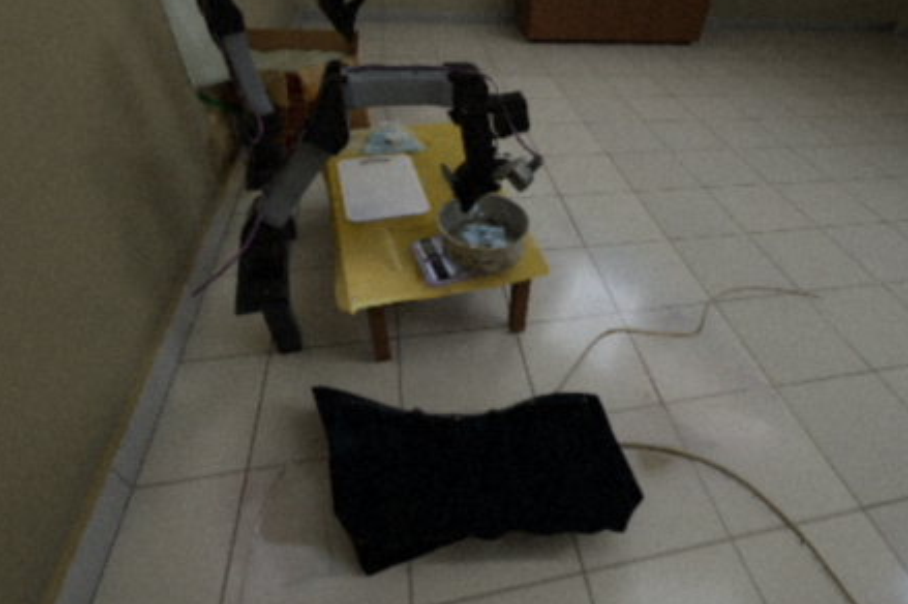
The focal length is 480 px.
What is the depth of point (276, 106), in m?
1.605
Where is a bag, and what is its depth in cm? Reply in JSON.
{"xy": [187, 34], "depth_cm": 129.8}
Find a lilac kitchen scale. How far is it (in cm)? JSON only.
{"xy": [441, 265], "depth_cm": 105.2}
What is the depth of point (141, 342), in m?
0.999
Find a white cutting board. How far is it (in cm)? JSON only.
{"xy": [375, 197], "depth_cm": 125.0}
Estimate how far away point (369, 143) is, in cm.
144.8
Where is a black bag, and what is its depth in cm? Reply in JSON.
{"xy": [524, 460], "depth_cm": 89.6}
